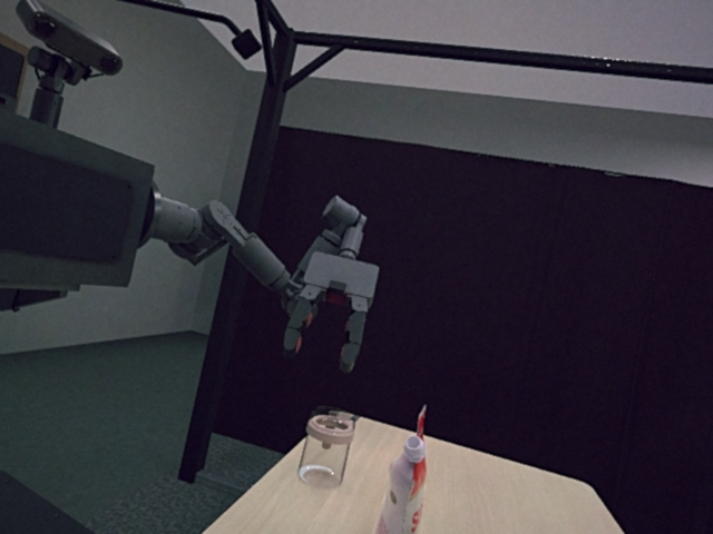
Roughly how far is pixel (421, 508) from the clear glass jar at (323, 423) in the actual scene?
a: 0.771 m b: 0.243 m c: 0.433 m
b
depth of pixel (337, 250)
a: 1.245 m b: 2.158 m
a
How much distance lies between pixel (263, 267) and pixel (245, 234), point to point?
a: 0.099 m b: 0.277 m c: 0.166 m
a
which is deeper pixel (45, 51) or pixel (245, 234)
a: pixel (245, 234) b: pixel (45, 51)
a
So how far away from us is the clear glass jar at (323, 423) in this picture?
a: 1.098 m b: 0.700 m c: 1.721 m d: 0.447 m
b
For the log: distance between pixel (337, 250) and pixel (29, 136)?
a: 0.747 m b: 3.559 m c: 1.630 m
a
